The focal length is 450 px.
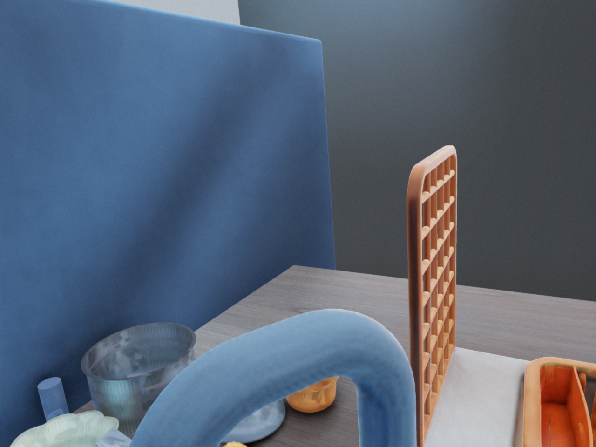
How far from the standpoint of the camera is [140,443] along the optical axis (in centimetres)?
10.1

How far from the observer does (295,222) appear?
0.951m

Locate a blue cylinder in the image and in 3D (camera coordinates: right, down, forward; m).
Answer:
[47, 395], at (-0.259, 0.178, 0.460)

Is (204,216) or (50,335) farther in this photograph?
(204,216)

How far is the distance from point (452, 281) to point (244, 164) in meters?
0.505

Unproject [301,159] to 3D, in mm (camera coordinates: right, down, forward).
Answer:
(7, -137, 956)

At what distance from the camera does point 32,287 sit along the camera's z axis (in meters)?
0.474

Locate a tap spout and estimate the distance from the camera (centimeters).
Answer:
[292,358], 11.2 centimeters

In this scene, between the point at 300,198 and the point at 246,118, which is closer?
the point at 246,118

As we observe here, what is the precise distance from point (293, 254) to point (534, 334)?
0.491 metres

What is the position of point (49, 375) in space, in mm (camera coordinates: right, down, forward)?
(-278, 170, 496)

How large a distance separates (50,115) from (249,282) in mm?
442

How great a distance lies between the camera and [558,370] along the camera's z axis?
0.328m

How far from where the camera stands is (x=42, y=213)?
0.479 m

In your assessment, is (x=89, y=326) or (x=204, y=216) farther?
(x=204, y=216)

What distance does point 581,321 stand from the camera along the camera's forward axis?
2.007ft

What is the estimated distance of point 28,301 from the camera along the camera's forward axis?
472 millimetres

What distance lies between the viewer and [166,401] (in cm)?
10.3

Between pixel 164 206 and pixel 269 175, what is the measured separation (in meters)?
0.270

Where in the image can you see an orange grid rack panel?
[445,284]
